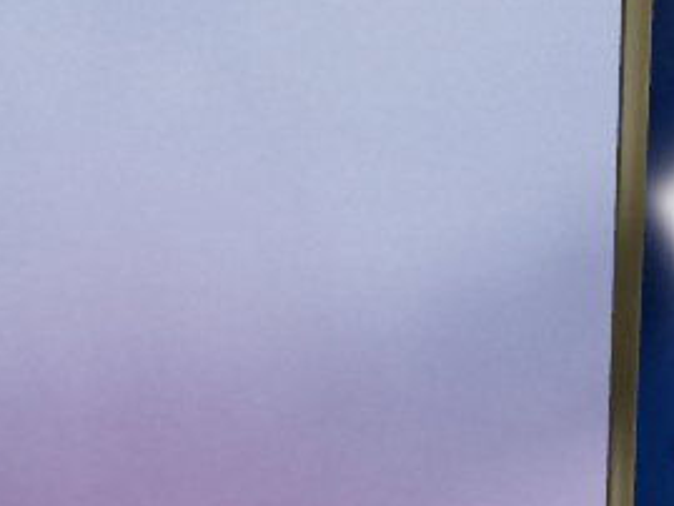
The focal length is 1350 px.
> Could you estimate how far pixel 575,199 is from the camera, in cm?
13.3 cm
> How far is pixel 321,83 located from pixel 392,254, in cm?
1.9 cm
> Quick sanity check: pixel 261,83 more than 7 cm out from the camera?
Yes
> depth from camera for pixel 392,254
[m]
0.134 m
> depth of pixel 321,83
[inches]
5.0 in
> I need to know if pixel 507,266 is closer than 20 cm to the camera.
Yes
